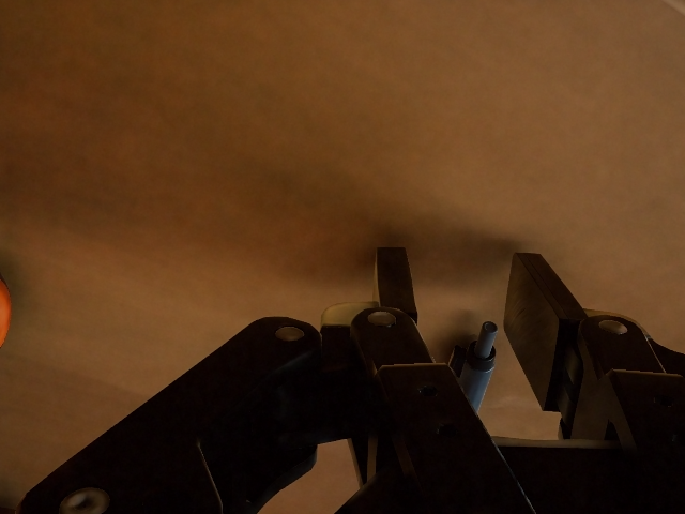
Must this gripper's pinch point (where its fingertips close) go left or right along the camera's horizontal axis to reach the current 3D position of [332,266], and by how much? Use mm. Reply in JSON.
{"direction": "left", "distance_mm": 30}

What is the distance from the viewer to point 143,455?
8.9 cm

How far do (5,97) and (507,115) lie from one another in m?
0.103

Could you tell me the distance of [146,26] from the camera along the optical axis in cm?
13.1

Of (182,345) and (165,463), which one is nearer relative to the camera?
(165,463)

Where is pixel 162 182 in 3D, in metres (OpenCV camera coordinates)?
(-0.041, -0.017, 0.157)

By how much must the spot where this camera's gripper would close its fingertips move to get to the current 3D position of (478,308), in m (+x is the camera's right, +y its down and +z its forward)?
(0.009, 0.006, 0.014)

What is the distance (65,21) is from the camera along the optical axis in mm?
131

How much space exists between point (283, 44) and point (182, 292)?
7.7cm

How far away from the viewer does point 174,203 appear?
0.162m

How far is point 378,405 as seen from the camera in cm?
10.3

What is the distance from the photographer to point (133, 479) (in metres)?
0.085

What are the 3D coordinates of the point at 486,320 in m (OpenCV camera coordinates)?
(0.039, 0.017, 0.191)

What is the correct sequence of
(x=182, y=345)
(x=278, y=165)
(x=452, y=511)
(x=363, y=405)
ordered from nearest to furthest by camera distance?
1. (x=452, y=511)
2. (x=363, y=405)
3. (x=278, y=165)
4. (x=182, y=345)

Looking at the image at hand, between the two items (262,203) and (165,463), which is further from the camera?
(262,203)

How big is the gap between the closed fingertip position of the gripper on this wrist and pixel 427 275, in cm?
0.8

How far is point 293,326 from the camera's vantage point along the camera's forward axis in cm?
12.3

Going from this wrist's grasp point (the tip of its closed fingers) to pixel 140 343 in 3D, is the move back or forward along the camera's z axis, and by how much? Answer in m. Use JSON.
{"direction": "forward", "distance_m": 0.024}

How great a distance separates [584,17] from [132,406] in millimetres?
170

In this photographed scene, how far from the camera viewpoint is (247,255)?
0.173 m

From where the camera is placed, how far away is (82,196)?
16.0cm

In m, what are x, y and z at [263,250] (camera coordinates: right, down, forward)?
(-0.019, -0.002, 0.172)

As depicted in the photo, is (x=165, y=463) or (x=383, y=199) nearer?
(x=165, y=463)

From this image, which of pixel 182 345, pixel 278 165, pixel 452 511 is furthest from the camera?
pixel 182 345

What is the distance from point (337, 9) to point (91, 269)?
93mm

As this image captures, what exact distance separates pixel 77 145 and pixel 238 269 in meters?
0.049

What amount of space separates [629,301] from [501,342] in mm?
36
